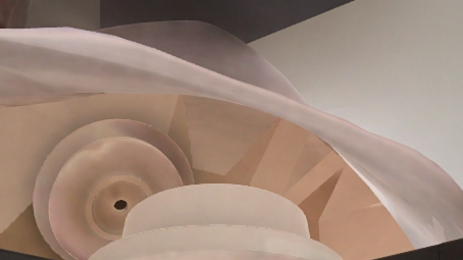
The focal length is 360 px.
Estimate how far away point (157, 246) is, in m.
0.076
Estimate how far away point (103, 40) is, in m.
0.061
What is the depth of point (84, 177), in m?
0.150
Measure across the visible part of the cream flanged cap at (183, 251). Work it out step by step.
Real size ~ 5.5 cm
Endpoints: (96, 251), (334, 251)
Apparent size = 334 - 96 = 238 px
